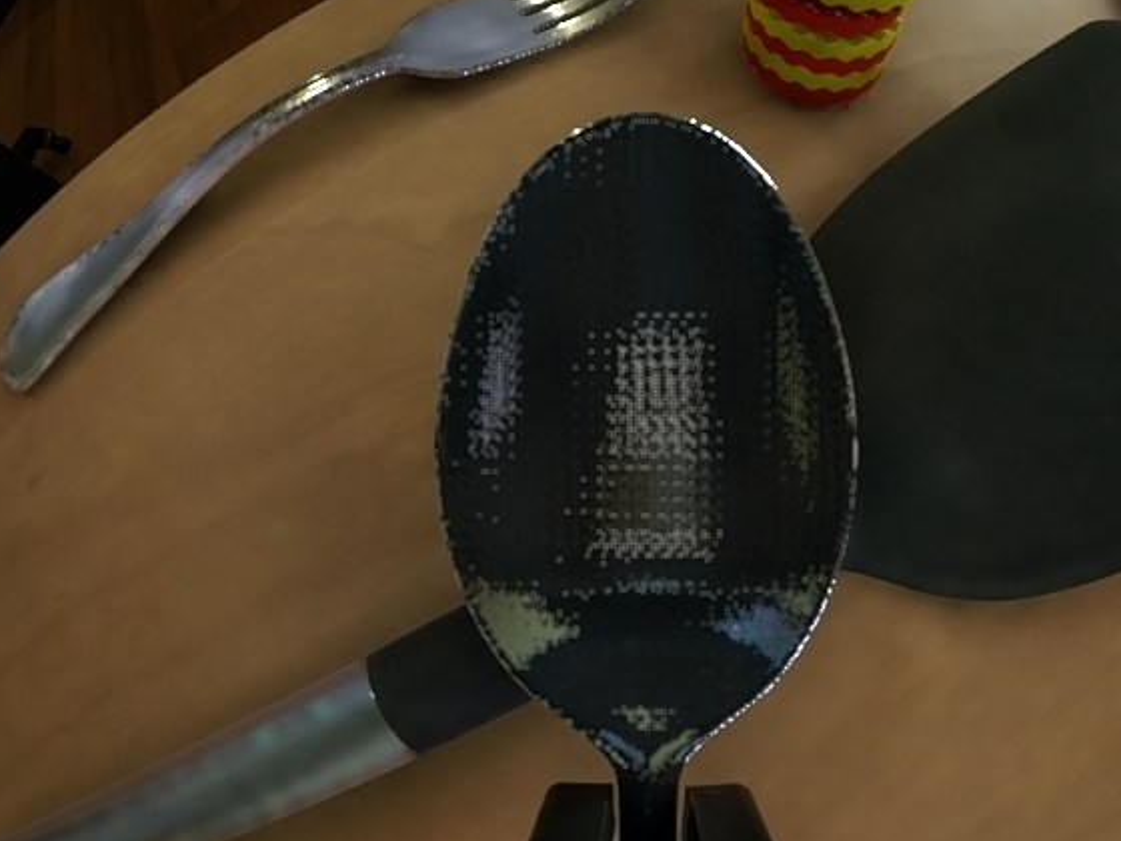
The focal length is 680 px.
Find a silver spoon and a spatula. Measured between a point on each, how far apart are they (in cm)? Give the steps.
Silver spoon: at (621, 437), depth ≈ 6.9 cm
Spatula: at (1093, 419), depth ≈ 9.8 cm
Gap across the image ≈ 7.9 cm
Depth gap = 9.8 − 6.9 = 2.9 cm
Distance = √(gap across the image² + depth gap²) = √(7.9² + 2.9²) = 8.4 cm
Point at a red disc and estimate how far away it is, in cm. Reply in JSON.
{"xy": [859, 63], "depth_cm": 11.4}
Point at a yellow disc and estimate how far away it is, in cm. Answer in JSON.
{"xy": [845, 83], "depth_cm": 12.0}
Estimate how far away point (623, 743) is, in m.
0.07
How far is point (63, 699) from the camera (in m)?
0.12
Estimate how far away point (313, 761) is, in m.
0.09
